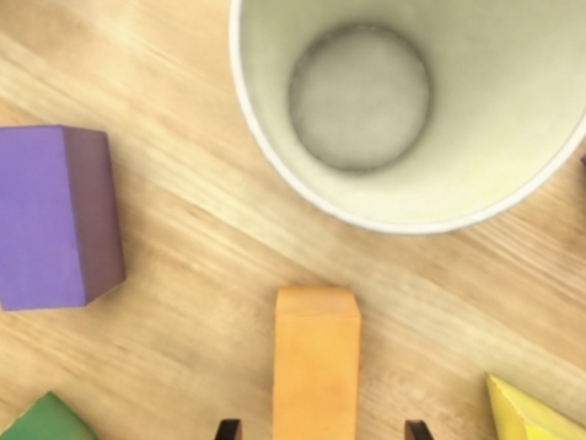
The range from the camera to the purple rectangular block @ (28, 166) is 0.16 meters.
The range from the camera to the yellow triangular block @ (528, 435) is 0.18 meters.
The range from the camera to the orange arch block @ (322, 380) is 0.17 meters.
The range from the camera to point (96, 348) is 0.21 meters.
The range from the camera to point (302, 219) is 0.20 meters.
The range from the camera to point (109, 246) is 0.19 meters.
